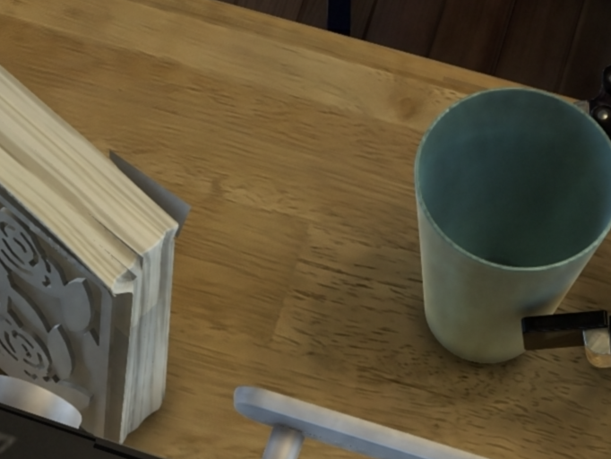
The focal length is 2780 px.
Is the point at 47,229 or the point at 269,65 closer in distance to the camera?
the point at 47,229

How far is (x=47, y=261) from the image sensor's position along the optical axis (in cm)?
114.1

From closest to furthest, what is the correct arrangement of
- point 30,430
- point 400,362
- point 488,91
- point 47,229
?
point 30,430 → point 47,229 → point 488,91 → point 400,362

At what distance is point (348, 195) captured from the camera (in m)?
1.314

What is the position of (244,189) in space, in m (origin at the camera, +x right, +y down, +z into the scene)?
(-0.029, -0.019, 1.312)

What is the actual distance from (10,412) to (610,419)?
345mm

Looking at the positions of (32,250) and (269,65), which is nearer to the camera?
(32,250)

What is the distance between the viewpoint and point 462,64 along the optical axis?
2.415 meters

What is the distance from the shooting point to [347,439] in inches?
40.61

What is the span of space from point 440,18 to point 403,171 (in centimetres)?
112.7

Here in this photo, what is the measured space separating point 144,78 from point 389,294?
16.2cm

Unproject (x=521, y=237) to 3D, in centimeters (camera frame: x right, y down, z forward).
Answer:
(10.0, 0.4, 128.0)

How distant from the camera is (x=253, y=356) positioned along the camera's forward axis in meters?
1.273

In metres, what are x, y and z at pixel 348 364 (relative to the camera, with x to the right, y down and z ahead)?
(0.019, 0.062, 1.274)

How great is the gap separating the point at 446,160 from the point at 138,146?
173mm

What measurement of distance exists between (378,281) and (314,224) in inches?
1.65

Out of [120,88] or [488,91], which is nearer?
[488,91]

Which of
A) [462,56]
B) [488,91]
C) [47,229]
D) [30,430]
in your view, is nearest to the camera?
[30,430]

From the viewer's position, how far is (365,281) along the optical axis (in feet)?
4.245

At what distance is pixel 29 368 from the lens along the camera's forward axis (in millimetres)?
1236

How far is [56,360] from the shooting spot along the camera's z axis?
47.42 inches

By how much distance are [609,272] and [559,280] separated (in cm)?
12.8

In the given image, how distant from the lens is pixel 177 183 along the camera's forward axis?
1.312 metres
